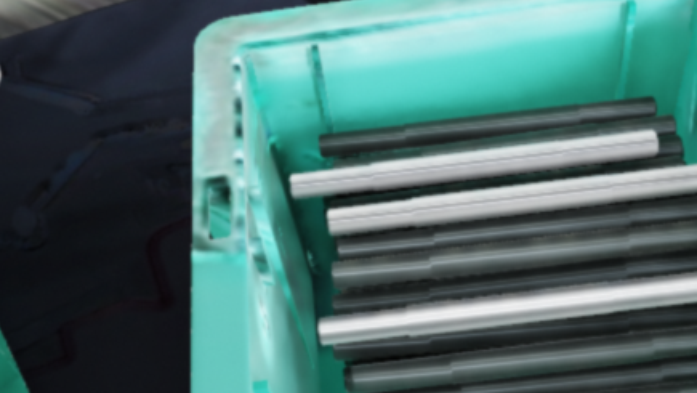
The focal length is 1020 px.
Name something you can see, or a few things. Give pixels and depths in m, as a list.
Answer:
- silver metal rod (358, 223): 0.358 m

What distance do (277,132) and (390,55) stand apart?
59mm

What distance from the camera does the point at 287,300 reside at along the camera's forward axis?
39.5 centimetres

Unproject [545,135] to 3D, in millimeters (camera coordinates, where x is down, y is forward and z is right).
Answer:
(-24, 395, 77)

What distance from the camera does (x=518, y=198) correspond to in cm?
35.4

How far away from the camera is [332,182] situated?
14.69 inches

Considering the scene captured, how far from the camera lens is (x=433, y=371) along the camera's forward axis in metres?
0.349

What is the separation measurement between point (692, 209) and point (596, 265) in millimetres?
39

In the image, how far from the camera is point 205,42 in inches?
15.06

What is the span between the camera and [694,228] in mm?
350

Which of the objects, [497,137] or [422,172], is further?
[497,137]

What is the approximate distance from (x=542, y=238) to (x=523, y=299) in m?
0.026

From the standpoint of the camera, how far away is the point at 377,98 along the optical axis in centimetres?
40.6

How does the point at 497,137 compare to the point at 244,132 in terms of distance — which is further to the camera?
the point at 497,137

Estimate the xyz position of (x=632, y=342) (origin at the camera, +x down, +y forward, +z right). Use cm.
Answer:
(5.0, 34.6, 9.7)

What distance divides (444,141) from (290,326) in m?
0.095

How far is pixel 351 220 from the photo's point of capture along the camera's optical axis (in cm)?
35.8
